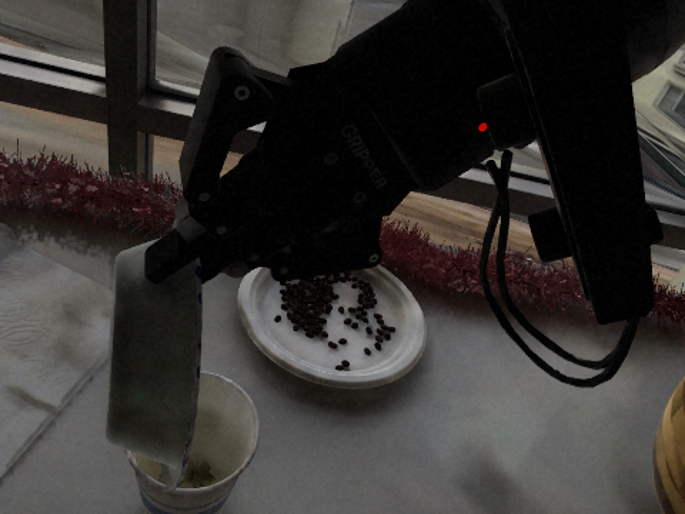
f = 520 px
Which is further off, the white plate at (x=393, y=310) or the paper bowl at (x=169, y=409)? The white plate.
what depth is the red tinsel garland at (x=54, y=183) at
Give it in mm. Roughly 600 mm.
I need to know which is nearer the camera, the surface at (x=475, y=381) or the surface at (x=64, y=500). The surface at (x=64, y=500).
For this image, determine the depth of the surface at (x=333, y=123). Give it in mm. Roughly 210 mm.
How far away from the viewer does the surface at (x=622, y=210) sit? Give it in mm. Roughly 157 mm.
